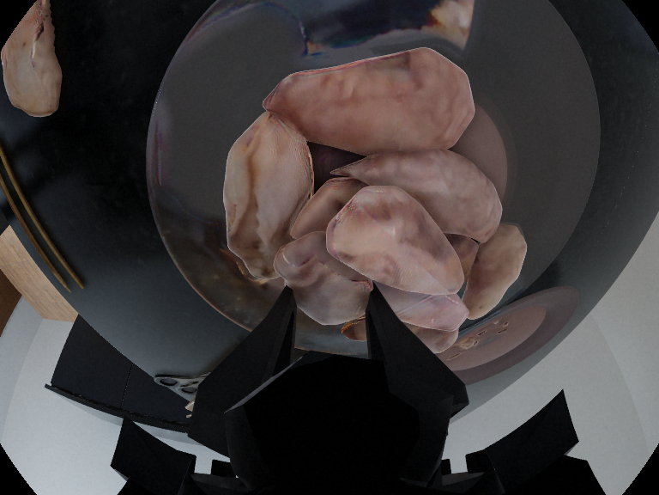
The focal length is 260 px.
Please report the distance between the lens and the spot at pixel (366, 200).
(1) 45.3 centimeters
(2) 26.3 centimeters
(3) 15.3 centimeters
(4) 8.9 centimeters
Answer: (4) 8.9 centimeters
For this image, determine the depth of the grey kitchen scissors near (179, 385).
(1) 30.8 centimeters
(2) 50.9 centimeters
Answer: (1) 30.8 centimeters
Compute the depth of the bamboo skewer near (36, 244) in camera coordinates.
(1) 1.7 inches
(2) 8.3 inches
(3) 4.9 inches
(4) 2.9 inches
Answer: (3) 4.9 inches
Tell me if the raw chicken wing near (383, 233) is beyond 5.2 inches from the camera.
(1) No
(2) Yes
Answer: (1) No
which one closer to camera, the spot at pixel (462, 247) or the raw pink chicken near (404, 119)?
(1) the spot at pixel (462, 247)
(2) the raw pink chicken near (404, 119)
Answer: (2) the raw pink chicken near (404, 119)
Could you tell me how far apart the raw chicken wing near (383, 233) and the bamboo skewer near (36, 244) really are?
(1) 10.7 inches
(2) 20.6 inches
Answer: (1) 10.7 inches
